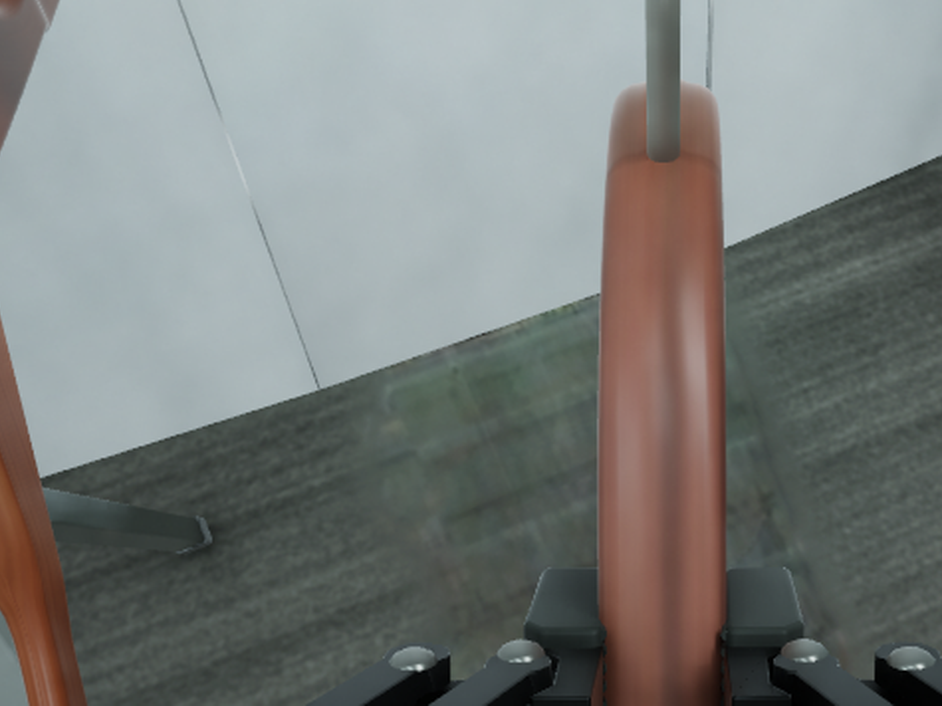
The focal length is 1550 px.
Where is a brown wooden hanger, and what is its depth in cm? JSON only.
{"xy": [679, 137], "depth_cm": 16.8}
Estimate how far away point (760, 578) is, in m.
0.17
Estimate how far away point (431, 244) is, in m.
1.45
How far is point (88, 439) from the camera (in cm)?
147.9
